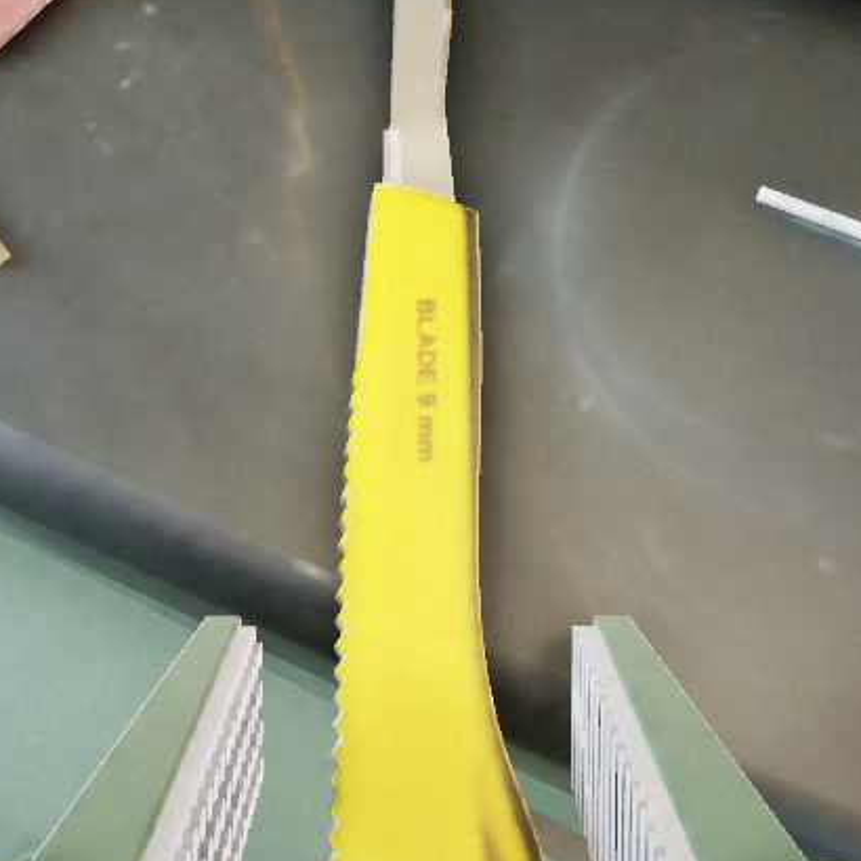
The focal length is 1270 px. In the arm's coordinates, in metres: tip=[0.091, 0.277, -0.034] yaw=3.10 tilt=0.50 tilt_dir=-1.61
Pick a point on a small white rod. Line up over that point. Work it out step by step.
Small white rod: at (796, 206)
Going straight down, the gripper lands at: (417, 714)
Offset right in the image ≈ 0.066 m
Offset up in the image ≈ 0.085 m
Image right, in the arm's axes = (cos(yaw), sin(yaw)) = (cos(3.10), sin(3.10)) = (-0.999, 0.042)
Image up, in the arm's axes = (-sin(yaw), cos(yaw)) = (-0.042, -0.999)
Move = offset right × image right + offset up × image up = 0.066 × (-0.999, 0.042) + 0.085 × (-0.042, -0.999) = (-0.070, -0.082) m
New position = tip + move = (0.091, 0.277) + (-0.070, -0.082) = (0.021, 0.195) m
Distance to move = √((-0.070)² + (-0.082)²) = 0.108 m
Lined up before moving (within 0.02 m)? 0.108 ≥ 0.02, so no
